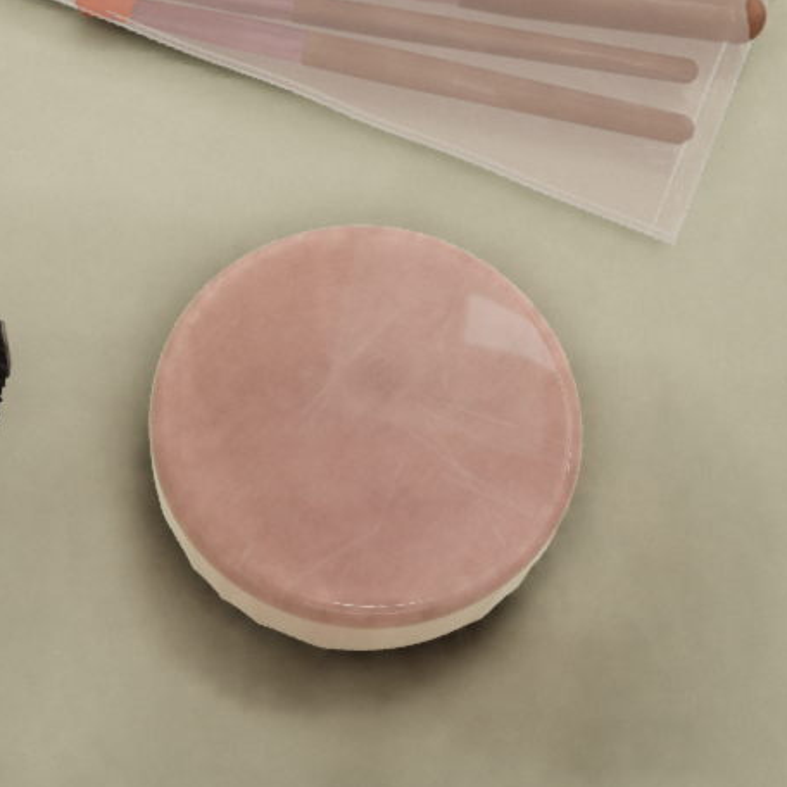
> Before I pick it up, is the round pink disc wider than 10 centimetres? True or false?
false
